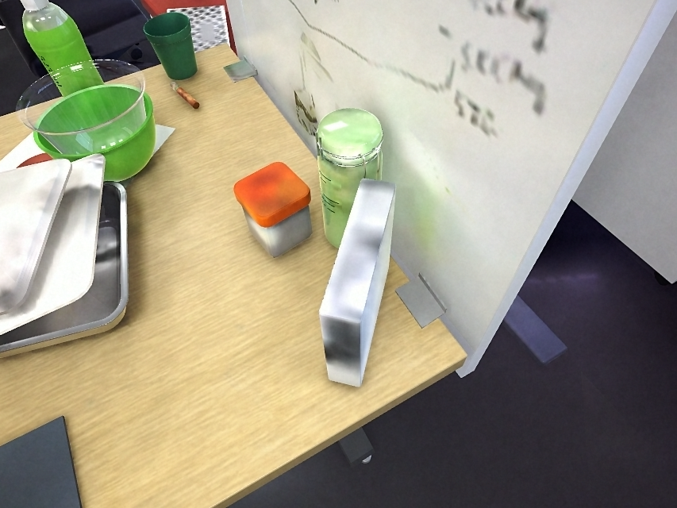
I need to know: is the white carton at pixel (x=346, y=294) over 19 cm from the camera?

yep

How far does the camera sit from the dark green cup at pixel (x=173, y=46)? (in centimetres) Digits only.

75.1

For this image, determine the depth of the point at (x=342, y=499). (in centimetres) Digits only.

107.7

